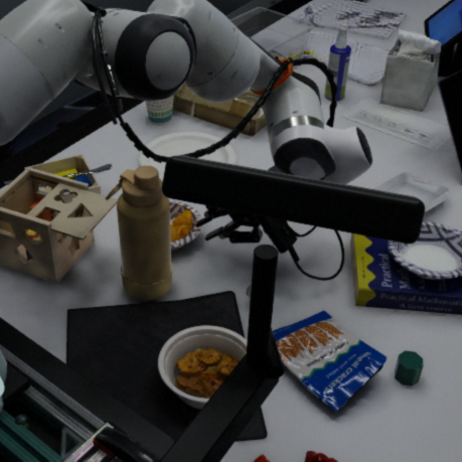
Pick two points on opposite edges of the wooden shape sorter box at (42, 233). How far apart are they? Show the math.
Real size: about 19.4 cm
Opposite edges: (29, 273), (62, 177)
Size in the image = sqrt((62 - 29)^2 + (273 - 177)^2) = 102 px
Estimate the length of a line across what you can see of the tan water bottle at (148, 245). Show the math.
Real size: about 9.0 cm
Opposite edges: (119, 247), (170, 245)
Size in the image = sqrt((170 - 119)^2 + (247 - 245)^2) = 51 px
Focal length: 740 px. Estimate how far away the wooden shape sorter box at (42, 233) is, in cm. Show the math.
Distance = focal length * real size / size in the image = 740 * 19.4 / 102 = 140.7 cm
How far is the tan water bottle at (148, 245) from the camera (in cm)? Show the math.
Distance = focal length * real size / size in the image = 740 * 9.0 / 51 = 130.6 cm
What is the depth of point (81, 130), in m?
3.252
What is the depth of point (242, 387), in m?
0.527
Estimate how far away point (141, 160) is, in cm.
168.5
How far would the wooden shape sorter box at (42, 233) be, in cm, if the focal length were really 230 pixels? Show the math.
Distance = focal length * real size / size in the image = 230 * 19.4 / 102 = 43.7 cm
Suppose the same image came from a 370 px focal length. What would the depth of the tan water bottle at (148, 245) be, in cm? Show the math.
Distance = focal length * real size / size in the image = 370 * 9.0 / 51 = 65.3 cm
